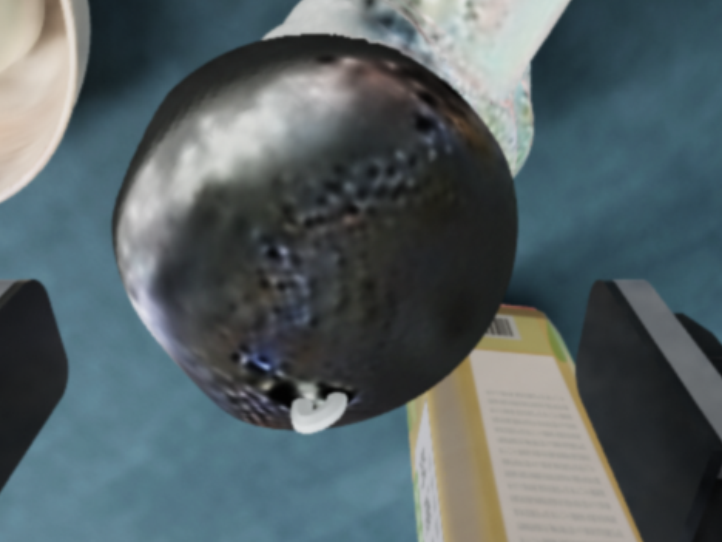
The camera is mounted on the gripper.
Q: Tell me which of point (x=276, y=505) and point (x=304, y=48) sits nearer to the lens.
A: point (x=304, y=48)
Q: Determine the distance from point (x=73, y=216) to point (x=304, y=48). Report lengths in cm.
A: 17.3
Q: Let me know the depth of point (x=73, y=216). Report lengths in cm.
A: 24.7
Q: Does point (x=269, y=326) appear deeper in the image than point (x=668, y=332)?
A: Yes
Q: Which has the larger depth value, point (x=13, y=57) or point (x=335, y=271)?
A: point (x=13, y=57)
